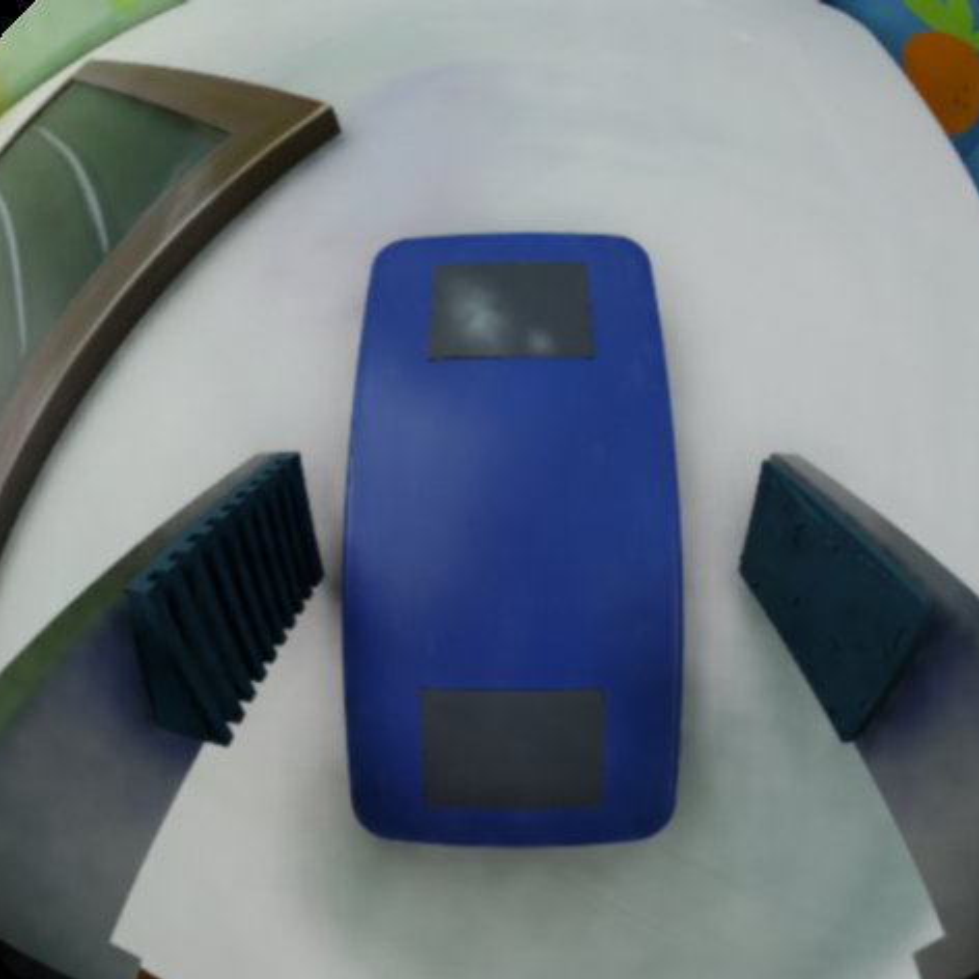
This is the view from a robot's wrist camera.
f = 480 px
### Of the eraser near (x=459, y=726) and the chalkboard near (x=59, y=231), which has the smaller depth?
eraser

### Teleop here, how wide is the eraser near (x=459, y=726) so I can set the jaws in cm?
5.4

